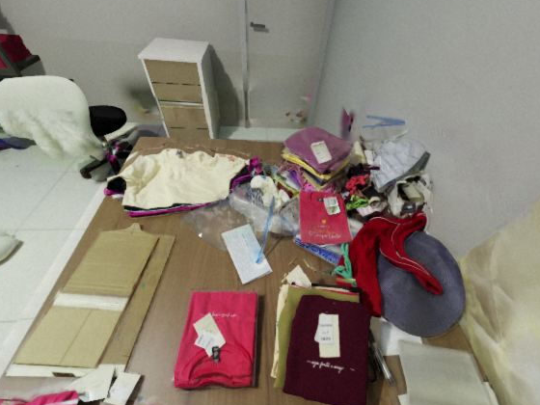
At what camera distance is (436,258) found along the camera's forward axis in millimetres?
747

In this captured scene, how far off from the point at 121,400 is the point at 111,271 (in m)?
0.348

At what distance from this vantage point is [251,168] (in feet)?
3.433

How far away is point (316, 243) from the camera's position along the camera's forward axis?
2.631 ft

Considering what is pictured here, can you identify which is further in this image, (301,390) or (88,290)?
(88,290)

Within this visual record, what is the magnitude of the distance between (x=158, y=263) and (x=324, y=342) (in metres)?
0.562

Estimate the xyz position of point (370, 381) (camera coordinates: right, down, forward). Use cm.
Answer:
(27.1, 46.4, 57.5)

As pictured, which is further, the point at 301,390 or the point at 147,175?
the point at 147,175

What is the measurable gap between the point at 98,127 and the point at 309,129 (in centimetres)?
145.1

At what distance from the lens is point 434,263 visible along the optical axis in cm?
74.2

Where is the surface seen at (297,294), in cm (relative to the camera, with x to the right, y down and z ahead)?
(8.0, 23.5, 58.3)

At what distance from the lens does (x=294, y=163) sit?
0.970 m

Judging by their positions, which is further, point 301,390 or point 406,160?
point 406,160

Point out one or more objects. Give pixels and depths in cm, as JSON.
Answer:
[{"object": "brown cardboard sheet", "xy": [150, 273], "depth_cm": 76.3}, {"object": "red garment", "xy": [362, 264], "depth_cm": 72.6}, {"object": "folded pinkish-red shirt", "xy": [320, 222], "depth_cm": 85.6}, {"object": "bagged pink shirt", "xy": [211, 350], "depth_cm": 60.6}]

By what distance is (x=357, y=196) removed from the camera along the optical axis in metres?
0.905

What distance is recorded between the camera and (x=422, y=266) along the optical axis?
0.705m

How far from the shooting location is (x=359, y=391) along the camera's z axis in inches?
19.89

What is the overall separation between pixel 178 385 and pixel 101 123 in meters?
1.935
